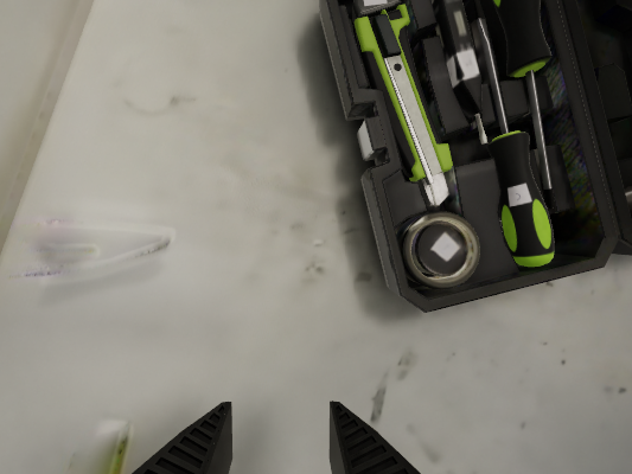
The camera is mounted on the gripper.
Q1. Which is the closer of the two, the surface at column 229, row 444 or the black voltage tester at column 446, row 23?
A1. The nearer one is the surface at column 229, row 444.

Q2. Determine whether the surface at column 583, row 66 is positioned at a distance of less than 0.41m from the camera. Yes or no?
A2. yes

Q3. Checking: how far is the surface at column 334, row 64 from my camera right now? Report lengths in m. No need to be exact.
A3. 0.20m from the camera.

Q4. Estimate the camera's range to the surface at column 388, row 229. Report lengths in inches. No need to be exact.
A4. Roughly 7in.

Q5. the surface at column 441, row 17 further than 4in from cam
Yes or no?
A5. yes

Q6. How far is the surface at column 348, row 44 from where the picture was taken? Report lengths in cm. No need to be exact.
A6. Around 18cm.

